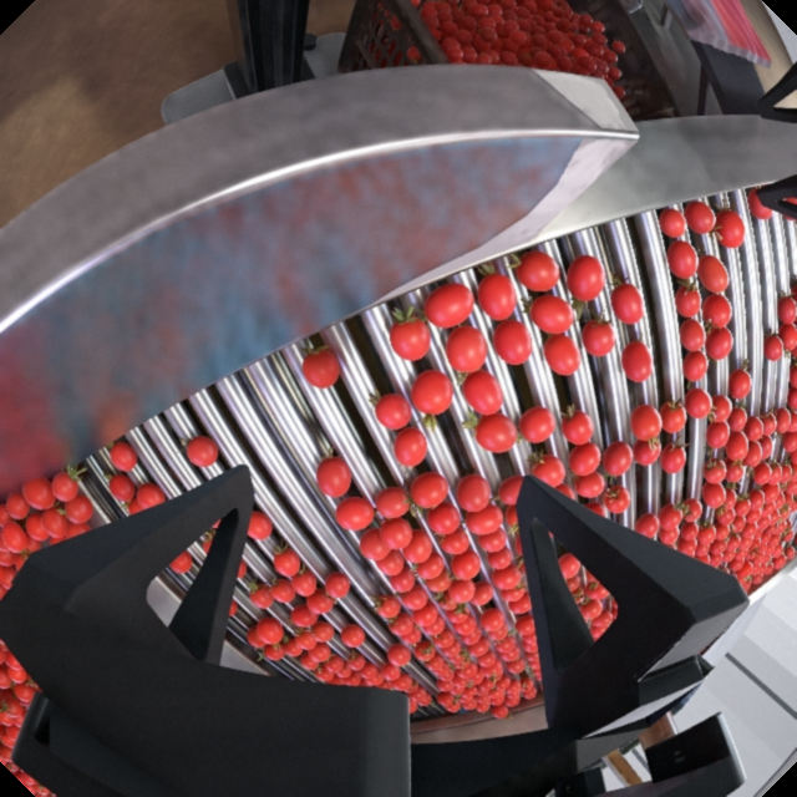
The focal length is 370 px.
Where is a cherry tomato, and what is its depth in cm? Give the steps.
Position in the image: (414, 442)
Opposite edges: (393, 448), (427, 448)
Size in pixels = 427 − 393 = 34 px
True size ≈ 2.4 cm
Distance from the camera = focal length × true size / size in pixels = 370 × 2.4 / 34 = 26.1 cm
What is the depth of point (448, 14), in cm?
33.0
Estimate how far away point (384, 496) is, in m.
0.28
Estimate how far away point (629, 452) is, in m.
0.27
